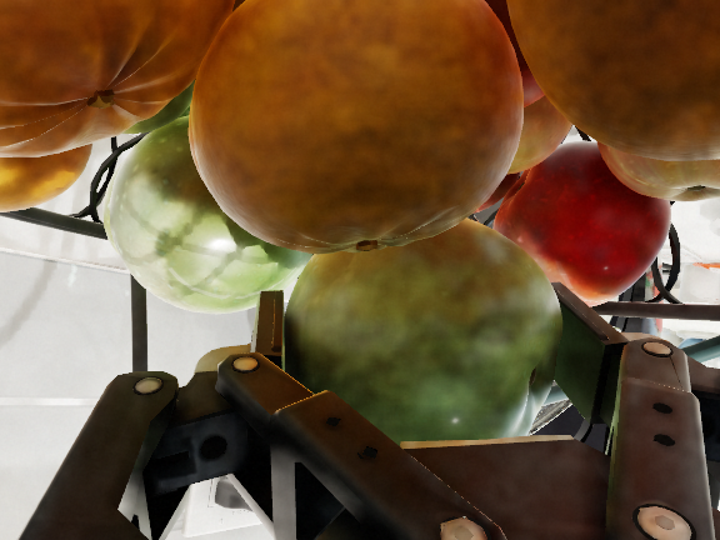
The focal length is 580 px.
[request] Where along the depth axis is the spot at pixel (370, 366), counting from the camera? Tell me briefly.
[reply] Depth: 124 millimetres.
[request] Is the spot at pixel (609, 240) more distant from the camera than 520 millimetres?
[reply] no
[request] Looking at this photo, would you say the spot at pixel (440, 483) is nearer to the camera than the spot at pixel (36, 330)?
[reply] yes
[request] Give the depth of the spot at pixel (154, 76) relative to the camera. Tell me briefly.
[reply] 77 millimetres.
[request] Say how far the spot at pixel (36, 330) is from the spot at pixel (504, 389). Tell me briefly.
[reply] Approximately 375 millimetres.
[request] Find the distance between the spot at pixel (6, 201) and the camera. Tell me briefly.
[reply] Depth: 141 millimetres.
